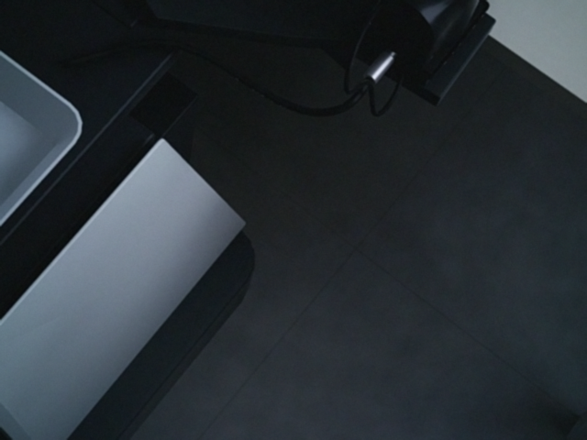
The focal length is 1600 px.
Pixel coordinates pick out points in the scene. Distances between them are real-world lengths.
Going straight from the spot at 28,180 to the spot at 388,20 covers 0.32 metres.
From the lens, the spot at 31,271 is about 1.30 metres away.
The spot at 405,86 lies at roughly 1.37 metres from the camera.
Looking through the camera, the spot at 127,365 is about 1.92 metres away.
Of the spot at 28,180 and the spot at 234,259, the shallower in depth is the spot at 28,180.
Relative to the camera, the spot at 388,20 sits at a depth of 1.30 metres.
